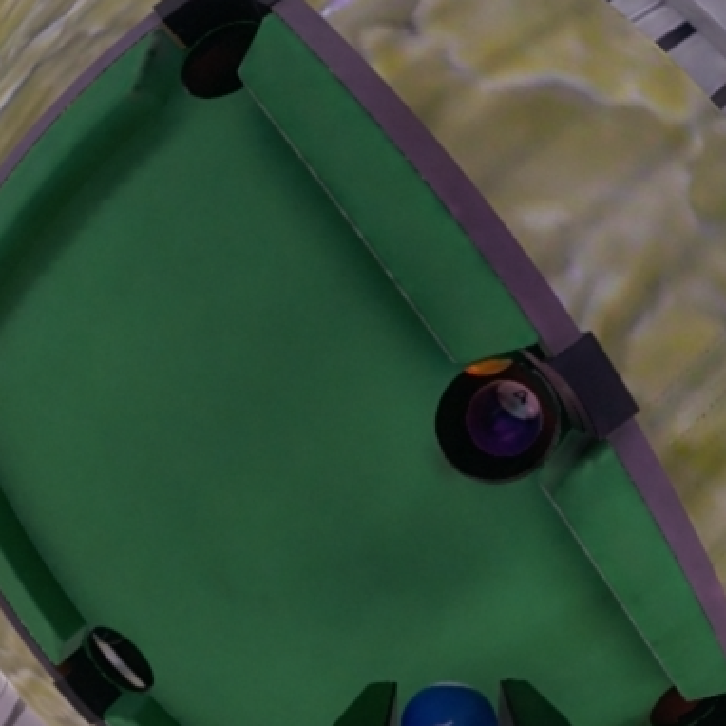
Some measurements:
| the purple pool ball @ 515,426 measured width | 0.024 meters. |
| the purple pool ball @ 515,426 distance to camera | 0.134 meters. |
